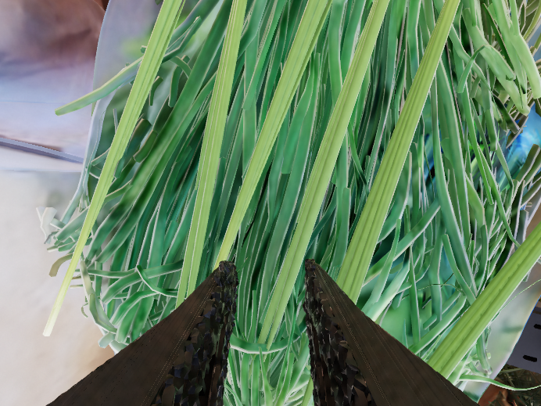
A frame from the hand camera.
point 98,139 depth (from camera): 202 millimeters
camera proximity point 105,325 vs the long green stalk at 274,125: the long green stalk at 274,125
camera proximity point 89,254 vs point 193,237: point 193,237
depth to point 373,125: 188 millimeters
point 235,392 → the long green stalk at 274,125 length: 168 millimeters
